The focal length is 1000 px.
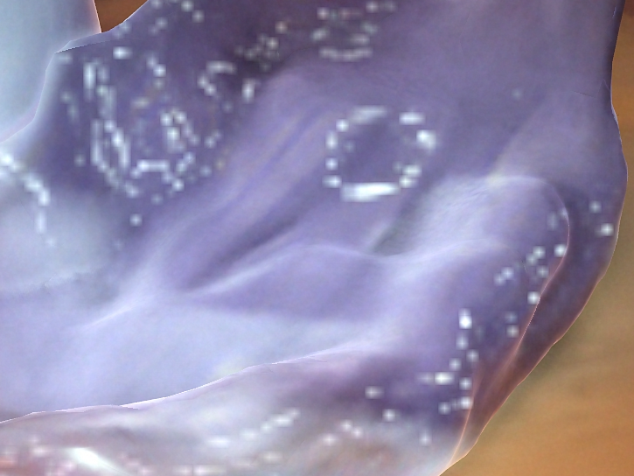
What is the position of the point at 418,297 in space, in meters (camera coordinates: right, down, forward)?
(0.021, 0.012, 0.203)

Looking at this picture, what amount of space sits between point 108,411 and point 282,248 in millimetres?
88

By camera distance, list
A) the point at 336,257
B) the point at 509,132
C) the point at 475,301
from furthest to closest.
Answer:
the point at 509,132 > the point at 336,257 > the point at 475,301

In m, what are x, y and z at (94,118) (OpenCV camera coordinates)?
(-0.056, -0.030, 0.251)

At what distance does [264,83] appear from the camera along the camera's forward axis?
27.0 centimetres

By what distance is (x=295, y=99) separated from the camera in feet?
0.854

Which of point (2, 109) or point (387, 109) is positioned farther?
point (387, 109)

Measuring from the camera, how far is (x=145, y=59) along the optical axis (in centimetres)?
25.1

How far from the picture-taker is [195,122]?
258 mm

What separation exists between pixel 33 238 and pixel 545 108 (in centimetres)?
12.8

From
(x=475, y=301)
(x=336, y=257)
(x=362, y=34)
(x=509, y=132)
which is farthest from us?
(x=362, y=34)

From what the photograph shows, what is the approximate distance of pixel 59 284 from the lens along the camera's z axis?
0.797ft

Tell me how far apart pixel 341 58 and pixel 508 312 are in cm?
9.9

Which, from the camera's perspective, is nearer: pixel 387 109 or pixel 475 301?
pixel 475 301

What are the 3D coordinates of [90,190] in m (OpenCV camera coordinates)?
(-0.057, -0.012, 0.254)

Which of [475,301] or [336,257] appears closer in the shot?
[475,301]

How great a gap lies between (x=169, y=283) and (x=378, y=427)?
0.075 m

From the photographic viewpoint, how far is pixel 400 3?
0.876 ft

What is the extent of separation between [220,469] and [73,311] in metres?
0.097

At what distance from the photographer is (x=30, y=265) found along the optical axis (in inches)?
9.38

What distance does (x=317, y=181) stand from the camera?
248 mm

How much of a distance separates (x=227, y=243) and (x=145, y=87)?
4.7 centimetres

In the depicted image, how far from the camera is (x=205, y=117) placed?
10.22 inches
